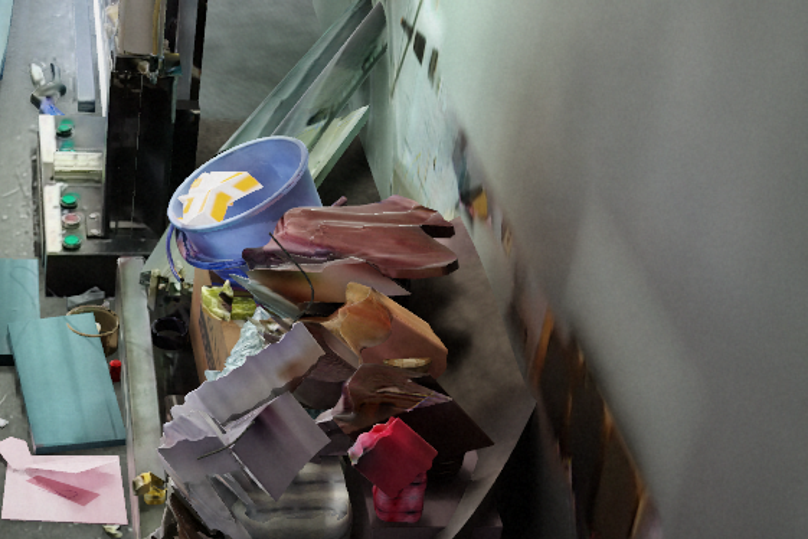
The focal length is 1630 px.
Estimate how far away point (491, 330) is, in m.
2.142
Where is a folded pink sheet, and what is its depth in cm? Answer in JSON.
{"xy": [84, 502], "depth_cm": 215.8}
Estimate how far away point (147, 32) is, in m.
2.360
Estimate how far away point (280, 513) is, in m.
1.819
